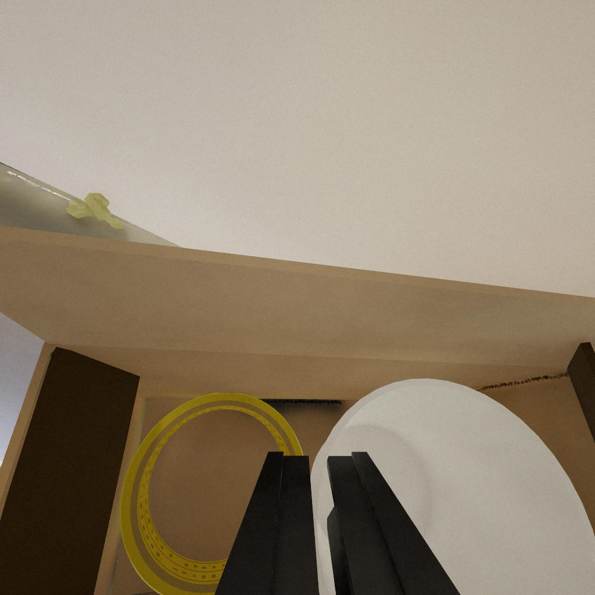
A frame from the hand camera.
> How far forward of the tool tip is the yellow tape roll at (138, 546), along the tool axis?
2.4 inches
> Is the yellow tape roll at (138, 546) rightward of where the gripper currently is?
no
